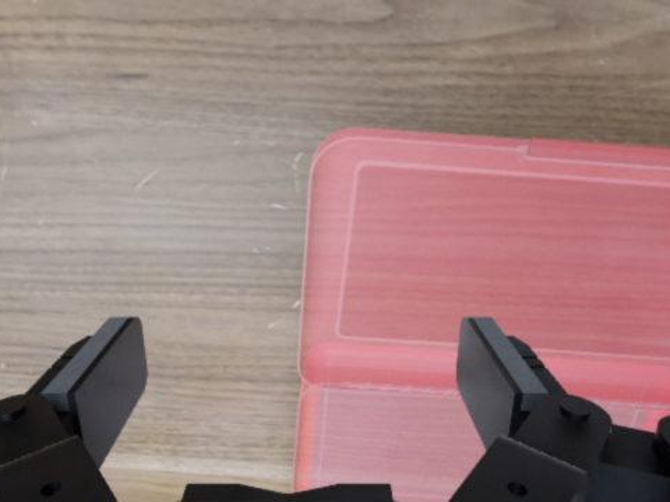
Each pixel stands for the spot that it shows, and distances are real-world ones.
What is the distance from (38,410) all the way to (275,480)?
238mm

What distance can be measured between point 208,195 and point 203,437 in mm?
144

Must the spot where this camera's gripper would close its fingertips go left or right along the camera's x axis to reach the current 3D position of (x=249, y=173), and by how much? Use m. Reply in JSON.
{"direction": "left", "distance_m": 0.032}

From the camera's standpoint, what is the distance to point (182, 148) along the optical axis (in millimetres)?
233

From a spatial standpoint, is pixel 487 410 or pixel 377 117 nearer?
pixel 487 410

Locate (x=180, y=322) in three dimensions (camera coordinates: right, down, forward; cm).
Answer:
(-8.3, 3.8, 26.3)

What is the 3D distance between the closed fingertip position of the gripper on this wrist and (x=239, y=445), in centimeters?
18.0

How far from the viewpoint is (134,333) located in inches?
4.97

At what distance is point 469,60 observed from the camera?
22.4cm

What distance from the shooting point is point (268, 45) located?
22.0 centimetres

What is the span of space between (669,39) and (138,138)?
0.795ft

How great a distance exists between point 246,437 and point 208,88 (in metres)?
0.193

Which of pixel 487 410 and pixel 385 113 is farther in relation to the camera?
pixel 385 113

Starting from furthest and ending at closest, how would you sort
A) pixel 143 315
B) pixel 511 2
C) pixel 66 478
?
pixel 143 315 → pixel 511 2 → pixel 66 478

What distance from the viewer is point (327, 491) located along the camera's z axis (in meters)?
0.074

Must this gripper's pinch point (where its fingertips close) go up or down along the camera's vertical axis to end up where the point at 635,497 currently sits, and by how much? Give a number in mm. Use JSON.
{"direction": "down", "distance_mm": 17}

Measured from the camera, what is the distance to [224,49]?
0.720 ft

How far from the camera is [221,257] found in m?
0.251

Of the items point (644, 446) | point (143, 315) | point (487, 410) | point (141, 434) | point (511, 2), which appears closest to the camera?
point (644, 446)

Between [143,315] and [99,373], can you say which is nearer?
[99,373]

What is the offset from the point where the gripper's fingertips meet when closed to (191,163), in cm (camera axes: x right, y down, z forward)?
(-5.9, -6.6, 9.5)

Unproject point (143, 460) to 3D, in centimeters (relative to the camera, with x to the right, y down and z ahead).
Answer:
(-11.4, 12.5, 29.2)

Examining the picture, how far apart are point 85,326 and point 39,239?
0.170 feet

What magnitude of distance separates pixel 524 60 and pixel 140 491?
317mm

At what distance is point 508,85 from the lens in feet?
0.748

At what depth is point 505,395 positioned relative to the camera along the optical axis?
0.102 meters

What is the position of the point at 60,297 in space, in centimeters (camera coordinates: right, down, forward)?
(-14.4, 2.5, 25.7)
